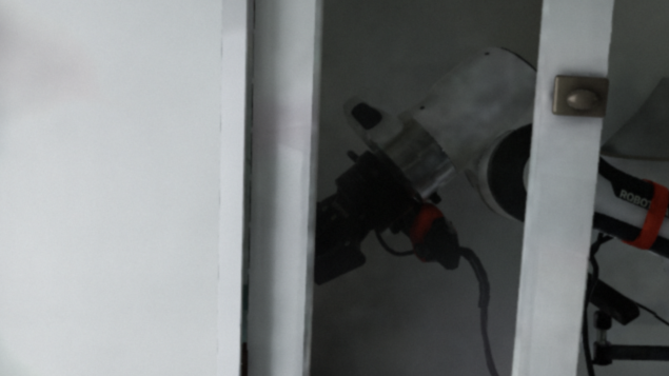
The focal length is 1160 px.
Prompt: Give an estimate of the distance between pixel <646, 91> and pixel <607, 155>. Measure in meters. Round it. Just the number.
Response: 0.15

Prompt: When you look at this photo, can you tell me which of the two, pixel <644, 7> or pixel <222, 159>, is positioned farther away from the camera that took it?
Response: pixel <644, 7>

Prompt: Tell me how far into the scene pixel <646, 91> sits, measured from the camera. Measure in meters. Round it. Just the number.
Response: 2.29

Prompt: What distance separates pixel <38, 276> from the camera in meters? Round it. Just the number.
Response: 1.01

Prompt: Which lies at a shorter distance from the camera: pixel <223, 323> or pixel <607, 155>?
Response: pixel <223, 323>

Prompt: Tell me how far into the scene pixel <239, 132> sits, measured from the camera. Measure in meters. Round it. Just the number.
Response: 0.98

